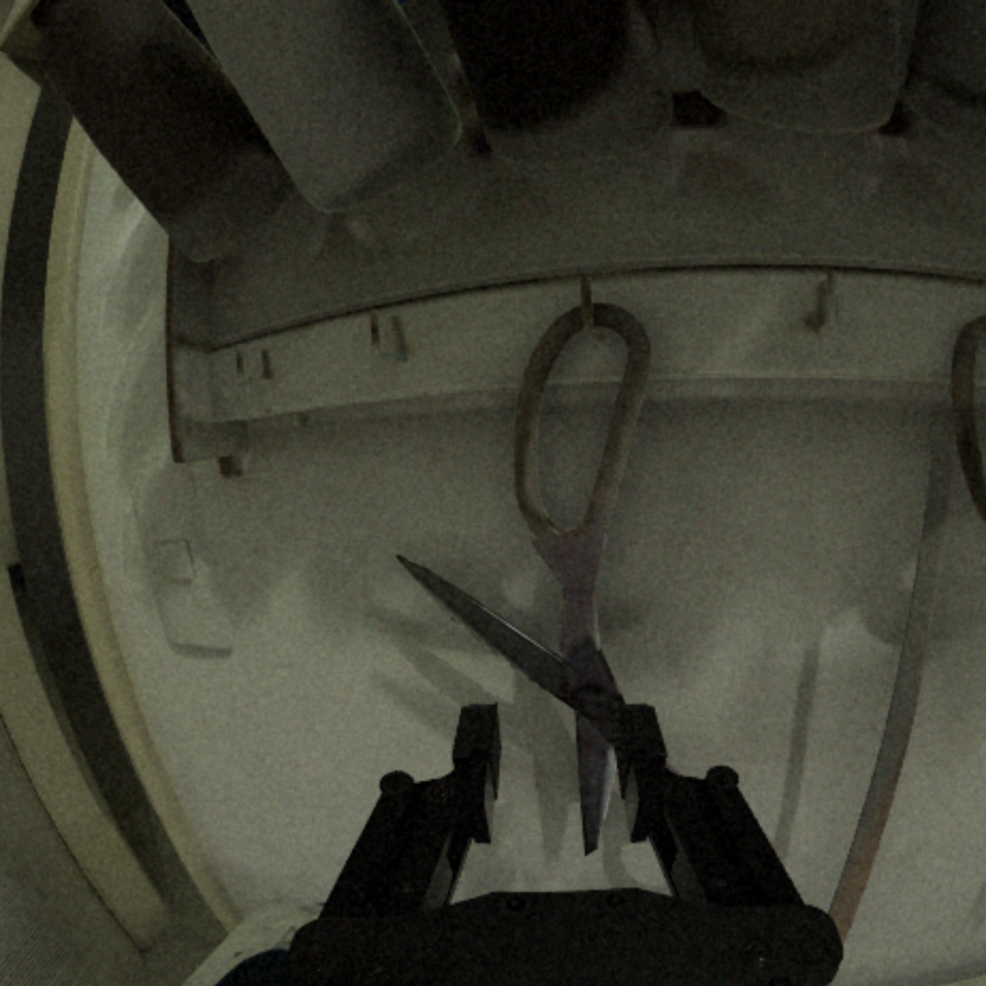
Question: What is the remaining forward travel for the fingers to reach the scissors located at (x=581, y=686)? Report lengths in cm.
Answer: 4 cm

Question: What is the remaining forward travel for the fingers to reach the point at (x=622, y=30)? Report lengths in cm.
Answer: 3 cm

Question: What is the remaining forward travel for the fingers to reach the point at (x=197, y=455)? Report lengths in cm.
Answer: 10 cm

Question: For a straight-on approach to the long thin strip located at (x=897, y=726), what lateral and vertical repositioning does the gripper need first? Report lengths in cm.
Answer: Right by 12 cm, then down by 3 cm

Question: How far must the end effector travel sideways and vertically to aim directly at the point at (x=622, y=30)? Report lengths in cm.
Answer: Right by 1 cm, then up by 17 cm

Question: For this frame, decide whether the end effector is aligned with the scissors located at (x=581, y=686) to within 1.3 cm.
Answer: No

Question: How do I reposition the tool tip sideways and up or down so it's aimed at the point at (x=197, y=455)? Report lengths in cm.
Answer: Left by 16 cm, then up by 4 cm

